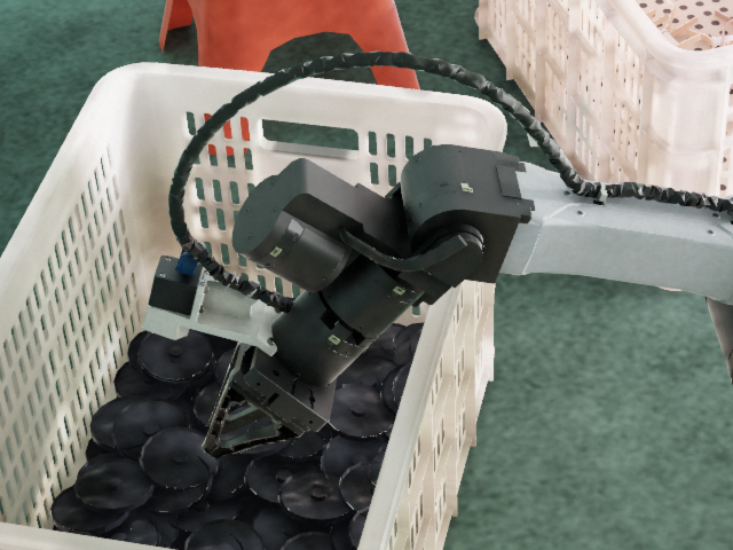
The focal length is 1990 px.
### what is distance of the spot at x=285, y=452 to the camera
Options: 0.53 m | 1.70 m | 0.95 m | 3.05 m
1.70 m

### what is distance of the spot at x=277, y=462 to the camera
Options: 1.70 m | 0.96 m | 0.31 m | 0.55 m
1.70 m

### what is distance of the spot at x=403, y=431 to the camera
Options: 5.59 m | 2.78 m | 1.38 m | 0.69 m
1.38 m

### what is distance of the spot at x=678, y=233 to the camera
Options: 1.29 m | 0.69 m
1.29 m

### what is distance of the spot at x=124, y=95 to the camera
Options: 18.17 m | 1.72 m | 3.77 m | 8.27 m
1.72 m

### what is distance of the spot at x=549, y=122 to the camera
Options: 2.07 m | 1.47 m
2.07 m

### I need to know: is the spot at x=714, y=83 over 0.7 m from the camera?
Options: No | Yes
Yes

